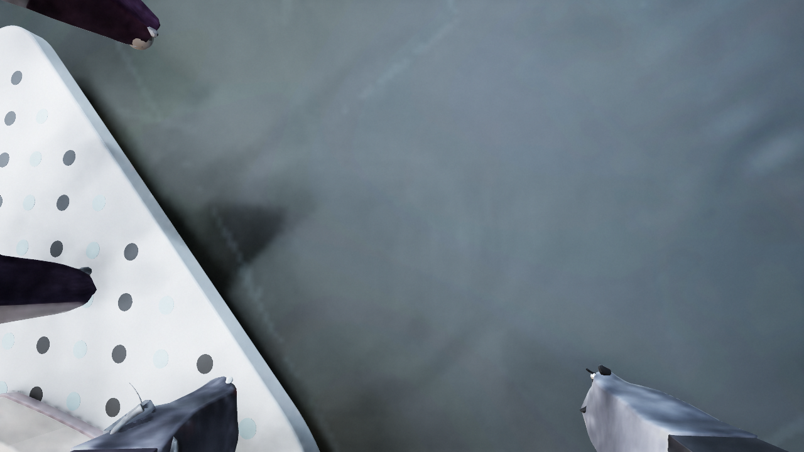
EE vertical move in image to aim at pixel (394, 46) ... up
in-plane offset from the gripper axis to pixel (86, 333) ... left 10.3 centimetres; down 3.7 centimetres
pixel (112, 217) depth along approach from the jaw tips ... 8.9 centimetres
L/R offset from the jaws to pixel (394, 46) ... left 0.4 centimetres
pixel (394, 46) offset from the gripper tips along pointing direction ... 12.2 centimetres
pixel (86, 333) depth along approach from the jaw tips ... 6.9 centimetres
